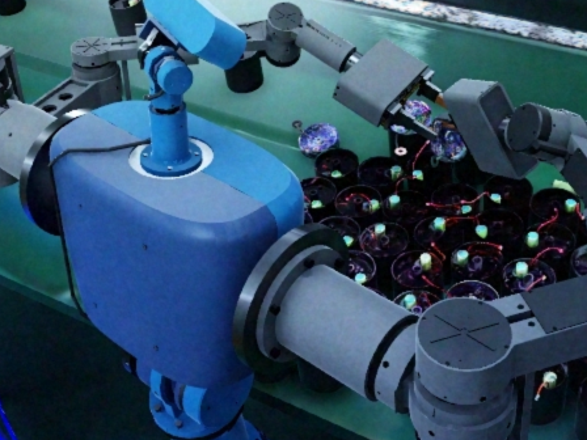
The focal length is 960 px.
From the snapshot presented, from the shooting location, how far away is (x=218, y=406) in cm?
117.5

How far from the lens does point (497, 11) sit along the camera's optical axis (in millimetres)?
2002

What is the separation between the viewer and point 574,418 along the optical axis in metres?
1.28

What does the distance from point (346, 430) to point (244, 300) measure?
456mm

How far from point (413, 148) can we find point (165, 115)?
725 millimetres

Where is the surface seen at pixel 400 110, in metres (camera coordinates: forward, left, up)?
(1.402, -0.157, 0.161)

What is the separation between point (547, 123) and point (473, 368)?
1.307ft

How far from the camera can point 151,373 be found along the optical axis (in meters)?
1.18

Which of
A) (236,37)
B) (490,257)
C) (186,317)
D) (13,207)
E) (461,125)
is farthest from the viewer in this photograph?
(13,207)

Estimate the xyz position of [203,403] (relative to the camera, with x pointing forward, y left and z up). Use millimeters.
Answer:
(1148, 107, -219)

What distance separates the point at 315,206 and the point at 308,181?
67 millimetres

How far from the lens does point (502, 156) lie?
4.213 feet

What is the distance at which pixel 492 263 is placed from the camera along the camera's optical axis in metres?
1.41

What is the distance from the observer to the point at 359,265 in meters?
1.44

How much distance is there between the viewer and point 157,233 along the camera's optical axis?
3.139ft

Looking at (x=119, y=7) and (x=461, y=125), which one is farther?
(x=119, y=7)

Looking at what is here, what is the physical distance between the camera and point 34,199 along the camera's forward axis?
114.4 cm

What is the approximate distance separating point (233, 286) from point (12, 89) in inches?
20.19

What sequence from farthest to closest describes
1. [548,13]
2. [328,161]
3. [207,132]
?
[548,13] → [328,161] → [207,132]

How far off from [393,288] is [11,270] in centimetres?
65.9

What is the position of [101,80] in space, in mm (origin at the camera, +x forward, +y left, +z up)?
(1476, 298, 217)

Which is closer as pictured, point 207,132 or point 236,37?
point 236,37

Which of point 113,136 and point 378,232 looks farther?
point 378,232
